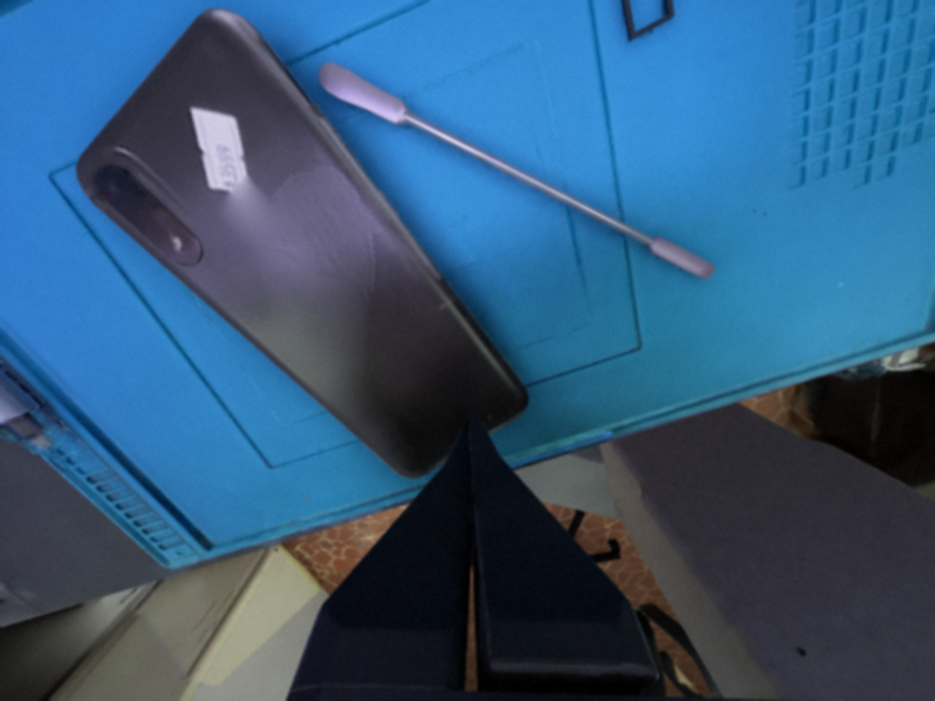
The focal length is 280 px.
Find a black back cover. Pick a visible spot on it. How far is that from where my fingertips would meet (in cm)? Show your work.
Where the fingertips would meet: pixel (472, 429), depth ≈ 11.3 cm
Black back cover: pixel (214, 212), depth ≈ 9.1 cm
Ahead = object depth - fingertip depth = 9.1 - 11.3 = -2.2 cm
Right of the fingertips ≈ -8.4 cm
Down from the fingertips ≈ -7.5 cm
Distance = √(ahead² + right² + down²) = √((-2.2)² + (-8.4)² + (-7.5)²) = 11.5 cm
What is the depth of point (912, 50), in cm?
9.5
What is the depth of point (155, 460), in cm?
14.3
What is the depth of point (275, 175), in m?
0.09
